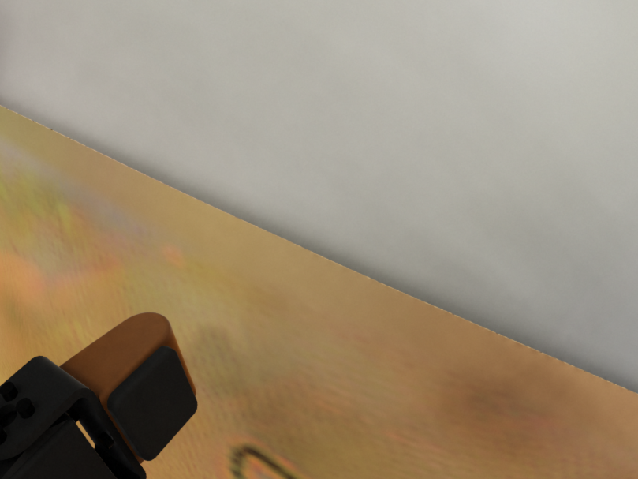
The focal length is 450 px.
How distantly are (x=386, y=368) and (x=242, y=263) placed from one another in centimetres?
5.5

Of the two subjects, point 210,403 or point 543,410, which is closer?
point 543,410

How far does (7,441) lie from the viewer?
0.064 meters

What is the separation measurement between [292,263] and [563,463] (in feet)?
0.364

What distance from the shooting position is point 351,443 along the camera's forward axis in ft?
0.463

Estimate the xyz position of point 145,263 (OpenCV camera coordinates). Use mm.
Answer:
(-63, 8, 154)

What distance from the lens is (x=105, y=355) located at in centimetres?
9.3

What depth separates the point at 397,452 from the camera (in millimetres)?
136

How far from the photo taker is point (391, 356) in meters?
0.130

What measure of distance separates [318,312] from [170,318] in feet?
0.190

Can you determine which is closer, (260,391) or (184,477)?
(260,391)

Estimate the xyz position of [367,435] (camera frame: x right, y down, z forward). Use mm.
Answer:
(15, 66, 138)

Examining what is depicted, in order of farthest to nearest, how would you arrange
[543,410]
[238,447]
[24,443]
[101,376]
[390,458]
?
[238,447]
[390,458]
[543,410]
[101,376]
[24,443]

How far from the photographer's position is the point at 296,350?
0.460 ft

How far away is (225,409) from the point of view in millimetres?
155

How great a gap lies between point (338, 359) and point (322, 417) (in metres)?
0.024

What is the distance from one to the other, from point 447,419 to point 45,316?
0.181 m

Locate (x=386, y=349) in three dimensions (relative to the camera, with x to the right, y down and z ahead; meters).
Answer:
(0.020, 0.033, 0.130)

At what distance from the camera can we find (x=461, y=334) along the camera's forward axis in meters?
0.122

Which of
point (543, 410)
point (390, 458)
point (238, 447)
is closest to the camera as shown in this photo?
point (543, 410)

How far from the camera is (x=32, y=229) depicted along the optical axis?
0.574 ft

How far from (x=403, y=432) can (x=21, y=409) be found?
0.365 feet

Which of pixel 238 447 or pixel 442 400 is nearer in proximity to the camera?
pixel 442 400
